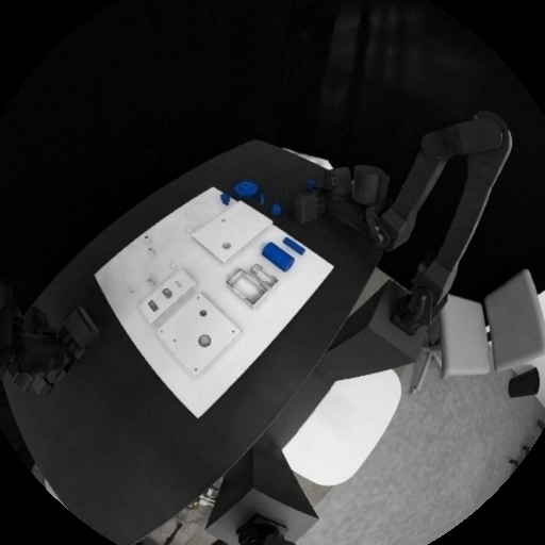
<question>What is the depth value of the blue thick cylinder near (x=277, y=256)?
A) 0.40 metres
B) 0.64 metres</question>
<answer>A</answer>
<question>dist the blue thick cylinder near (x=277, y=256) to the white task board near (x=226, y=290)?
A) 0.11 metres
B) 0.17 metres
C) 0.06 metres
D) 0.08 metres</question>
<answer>A</answer>
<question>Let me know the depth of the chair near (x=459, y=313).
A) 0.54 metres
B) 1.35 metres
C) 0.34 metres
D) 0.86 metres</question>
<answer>D</answer>
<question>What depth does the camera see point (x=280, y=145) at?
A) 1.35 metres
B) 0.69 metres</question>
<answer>A</answer>
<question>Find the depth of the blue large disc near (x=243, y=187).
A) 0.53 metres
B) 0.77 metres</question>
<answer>A</answer>
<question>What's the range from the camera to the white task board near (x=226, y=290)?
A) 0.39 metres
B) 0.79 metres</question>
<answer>A</answer>
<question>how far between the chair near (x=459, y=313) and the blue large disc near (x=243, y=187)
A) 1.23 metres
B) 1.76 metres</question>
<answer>A</answer>
